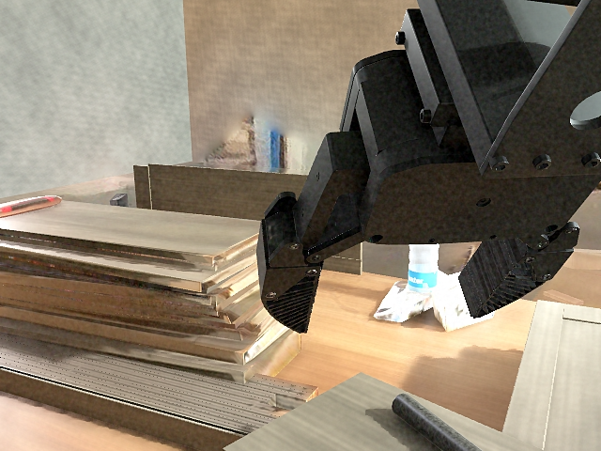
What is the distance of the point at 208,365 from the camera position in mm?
971

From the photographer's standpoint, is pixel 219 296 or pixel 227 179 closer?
pixel 219 296

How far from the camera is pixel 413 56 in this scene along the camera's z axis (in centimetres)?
19.5

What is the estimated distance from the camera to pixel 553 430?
25.32 inches

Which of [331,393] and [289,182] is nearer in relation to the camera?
[331,393]

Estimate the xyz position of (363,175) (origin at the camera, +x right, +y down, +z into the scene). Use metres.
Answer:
(0.023, -0.018, 0.214)

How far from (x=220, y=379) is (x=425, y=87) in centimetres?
85.1

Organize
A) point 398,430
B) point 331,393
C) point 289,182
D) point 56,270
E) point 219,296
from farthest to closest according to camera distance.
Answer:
point 289,182 > point 56,270 > point 219,296 > point 331,393 > point 398,430

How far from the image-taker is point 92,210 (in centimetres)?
124.1

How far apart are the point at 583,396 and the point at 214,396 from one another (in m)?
0.515

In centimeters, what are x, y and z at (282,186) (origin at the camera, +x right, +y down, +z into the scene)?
(-5.0, -10.7, 163.1)

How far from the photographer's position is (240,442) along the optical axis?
0.618 m

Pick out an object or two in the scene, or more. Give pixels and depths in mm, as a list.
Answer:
- long grey strip (93, 401): 921 mm
- clear water bottle (419, 277): 1323 mm
- crumpled white wrapper (392, 308): 1279 mm

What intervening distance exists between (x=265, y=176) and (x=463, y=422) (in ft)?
3.598

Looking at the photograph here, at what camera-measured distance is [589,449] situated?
0.610m

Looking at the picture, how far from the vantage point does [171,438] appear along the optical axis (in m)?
0.866

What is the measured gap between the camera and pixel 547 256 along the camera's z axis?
0.904ft

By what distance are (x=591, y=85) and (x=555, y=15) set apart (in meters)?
0.059
